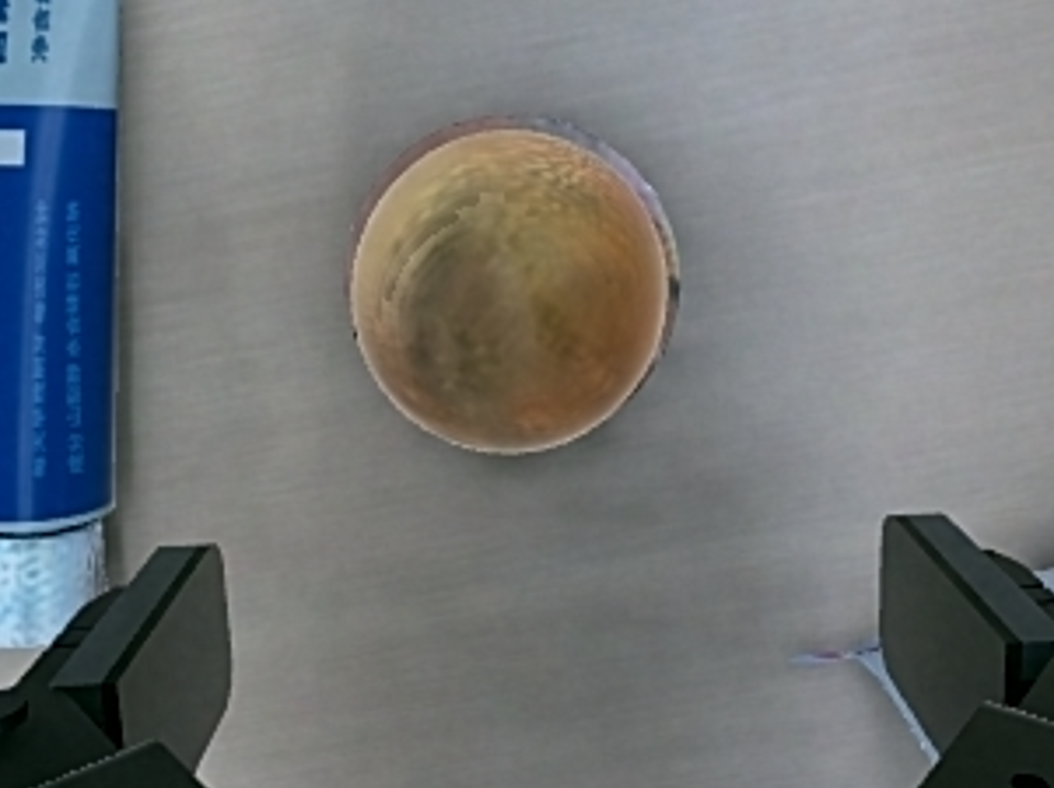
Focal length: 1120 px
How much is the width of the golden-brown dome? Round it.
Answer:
About 8 cm
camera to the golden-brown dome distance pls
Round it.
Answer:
About 22 cm
